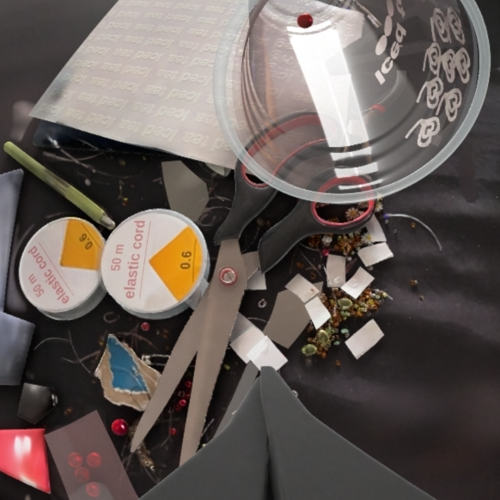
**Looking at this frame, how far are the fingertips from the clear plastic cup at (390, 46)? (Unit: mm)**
151 millimetres

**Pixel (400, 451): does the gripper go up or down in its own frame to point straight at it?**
Down

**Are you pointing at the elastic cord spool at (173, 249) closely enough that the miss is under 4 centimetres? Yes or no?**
No

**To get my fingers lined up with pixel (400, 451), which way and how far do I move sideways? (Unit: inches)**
3.0 inches to the right

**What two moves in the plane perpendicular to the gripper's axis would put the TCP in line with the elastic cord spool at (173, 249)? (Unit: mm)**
51 millimetres to the left, then 13 millimetres down

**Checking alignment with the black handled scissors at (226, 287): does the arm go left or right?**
Left

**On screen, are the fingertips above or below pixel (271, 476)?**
Above

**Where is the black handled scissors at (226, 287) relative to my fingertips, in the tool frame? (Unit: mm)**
20 millimetres to the left, then 31 millimetres down, then 126 millimetres forward

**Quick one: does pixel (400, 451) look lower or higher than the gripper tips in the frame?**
Lower

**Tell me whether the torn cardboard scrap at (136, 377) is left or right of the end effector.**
Left

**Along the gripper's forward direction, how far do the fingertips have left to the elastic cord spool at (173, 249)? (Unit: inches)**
5.5 inches

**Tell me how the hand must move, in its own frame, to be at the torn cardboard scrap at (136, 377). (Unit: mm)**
70 millimetres to the left, then 75 millimetres down, then 98 millimetres forward

